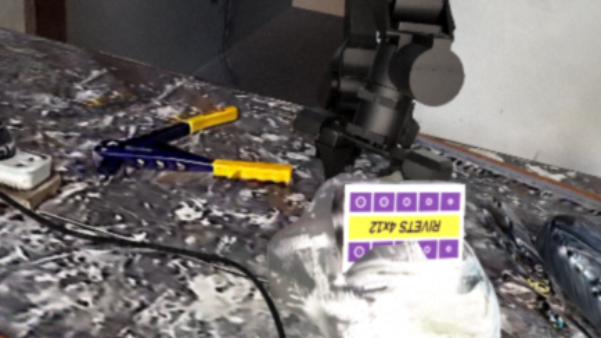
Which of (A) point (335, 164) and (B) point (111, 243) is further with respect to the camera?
(A) point (335, 164)

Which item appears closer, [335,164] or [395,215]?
[395,215]

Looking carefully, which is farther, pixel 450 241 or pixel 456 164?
pixel 456 164

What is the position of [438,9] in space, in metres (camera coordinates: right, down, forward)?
(0.146, -0.169, 0.610)

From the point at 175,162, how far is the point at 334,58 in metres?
0.256

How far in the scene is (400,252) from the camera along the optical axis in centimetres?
50.0

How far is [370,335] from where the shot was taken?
1.569 feet

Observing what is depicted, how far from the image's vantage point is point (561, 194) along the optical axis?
2.683 feet

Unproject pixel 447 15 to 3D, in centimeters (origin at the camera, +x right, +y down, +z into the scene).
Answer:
(15.7, -16.3, 61.2)

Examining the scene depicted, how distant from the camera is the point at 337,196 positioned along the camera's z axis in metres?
0.502

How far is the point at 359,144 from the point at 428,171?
9.9 centimetres

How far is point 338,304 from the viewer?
1.599 ft

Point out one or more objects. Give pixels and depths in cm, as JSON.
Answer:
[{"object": "white plastic bag", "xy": [438, 324], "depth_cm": 47.3}]

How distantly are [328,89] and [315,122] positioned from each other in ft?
0.382

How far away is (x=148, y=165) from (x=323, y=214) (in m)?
0.288

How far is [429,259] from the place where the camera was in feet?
1.690

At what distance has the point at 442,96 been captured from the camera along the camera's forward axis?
0.562 m

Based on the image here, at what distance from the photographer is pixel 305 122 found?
2.239 ft
